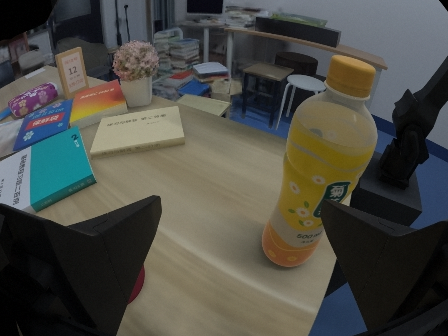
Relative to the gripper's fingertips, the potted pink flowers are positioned 22.0 centimeters to the left, 12.5 centimeters up and 36.5 centimeters forward.
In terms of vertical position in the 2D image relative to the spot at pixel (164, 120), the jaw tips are further down.
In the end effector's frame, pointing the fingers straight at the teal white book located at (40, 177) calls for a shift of 34.0 centimeters to the left and 5.7 centimeters down.
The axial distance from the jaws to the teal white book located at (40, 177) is 15.7 centimeters.
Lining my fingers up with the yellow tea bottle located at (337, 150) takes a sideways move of 5.5 centimeters to the right.
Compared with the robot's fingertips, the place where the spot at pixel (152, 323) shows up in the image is lower.
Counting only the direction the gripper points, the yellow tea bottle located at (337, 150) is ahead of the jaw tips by 1.1 centimeters.
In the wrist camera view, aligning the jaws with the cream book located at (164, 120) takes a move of 14.4 centimeters to the left and 1.1 centimeters up.
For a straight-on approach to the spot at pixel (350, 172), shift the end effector 6.8 centimeters to the right and 1.3 centimeters up.
